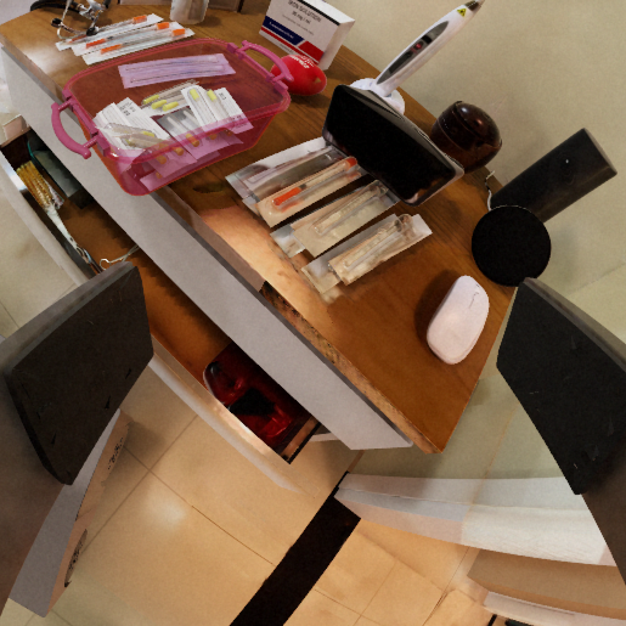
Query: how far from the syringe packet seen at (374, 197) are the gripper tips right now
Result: 29.2 cm
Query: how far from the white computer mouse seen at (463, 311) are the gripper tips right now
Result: 29.2 cm
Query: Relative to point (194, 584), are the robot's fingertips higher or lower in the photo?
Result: higher
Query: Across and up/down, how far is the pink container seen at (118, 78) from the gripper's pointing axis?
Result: 19.5 cm left; 13.7 cm up
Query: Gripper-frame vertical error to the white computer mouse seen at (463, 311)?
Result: 10.5 cm down
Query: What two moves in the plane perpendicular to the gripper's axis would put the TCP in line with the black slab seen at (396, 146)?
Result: 7.2 cm right; 4.8 cm up
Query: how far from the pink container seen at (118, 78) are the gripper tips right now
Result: 35.2 cm
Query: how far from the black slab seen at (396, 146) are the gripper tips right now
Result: 30.8 cm
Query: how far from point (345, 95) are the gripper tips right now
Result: 33.4 cm
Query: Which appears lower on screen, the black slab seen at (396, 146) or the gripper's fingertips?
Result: the gripper's fingertips
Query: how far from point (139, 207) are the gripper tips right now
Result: 37.5 cm
